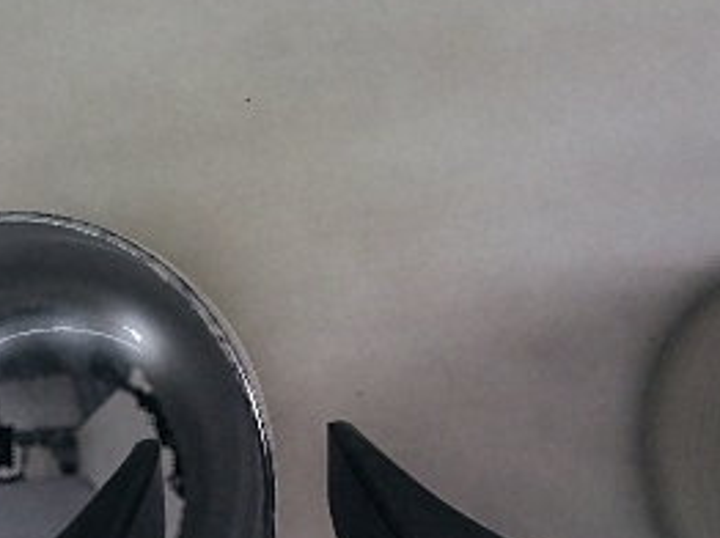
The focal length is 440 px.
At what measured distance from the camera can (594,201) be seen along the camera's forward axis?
0.18m

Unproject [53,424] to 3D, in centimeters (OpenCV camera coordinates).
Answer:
(-11.5, 5.8, 14.8)

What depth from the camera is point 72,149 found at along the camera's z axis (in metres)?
0.16

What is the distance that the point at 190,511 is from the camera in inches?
5.62

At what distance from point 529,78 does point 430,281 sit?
8.8 cm

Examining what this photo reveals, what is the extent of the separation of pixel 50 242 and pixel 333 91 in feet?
0.39

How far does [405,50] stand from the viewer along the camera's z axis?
17.9cm

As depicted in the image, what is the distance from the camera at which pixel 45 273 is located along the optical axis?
5.07 inches

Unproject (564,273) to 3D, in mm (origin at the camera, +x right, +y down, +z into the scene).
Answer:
(68, 0, 181)

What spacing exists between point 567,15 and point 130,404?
0.22 metres

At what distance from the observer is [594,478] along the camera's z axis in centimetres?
17.9

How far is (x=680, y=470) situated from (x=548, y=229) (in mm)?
82

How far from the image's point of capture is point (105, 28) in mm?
164

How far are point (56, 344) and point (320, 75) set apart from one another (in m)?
0.15

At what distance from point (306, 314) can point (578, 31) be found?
5.98 inches

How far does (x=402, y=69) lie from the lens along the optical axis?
7.02 inches

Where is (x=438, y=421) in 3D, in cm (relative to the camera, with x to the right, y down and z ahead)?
(2.3, 5.3, 17.3)

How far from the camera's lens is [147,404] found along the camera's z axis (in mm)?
152
